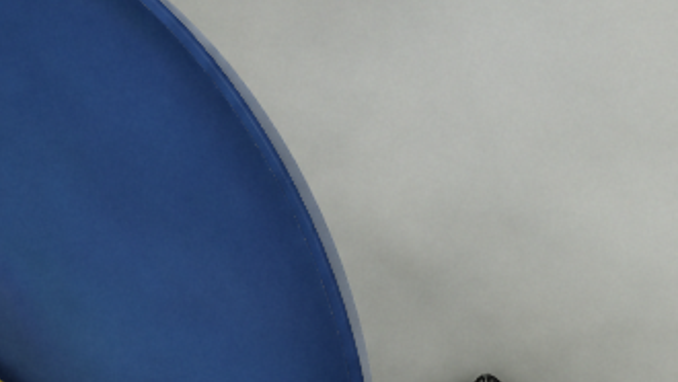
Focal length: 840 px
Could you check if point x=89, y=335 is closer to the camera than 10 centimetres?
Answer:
No
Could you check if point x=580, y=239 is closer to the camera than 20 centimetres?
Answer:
No
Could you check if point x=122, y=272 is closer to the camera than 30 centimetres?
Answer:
Yes
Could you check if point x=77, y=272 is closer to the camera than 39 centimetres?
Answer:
Yes
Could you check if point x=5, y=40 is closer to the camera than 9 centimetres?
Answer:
No
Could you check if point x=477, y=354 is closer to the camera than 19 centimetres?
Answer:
No
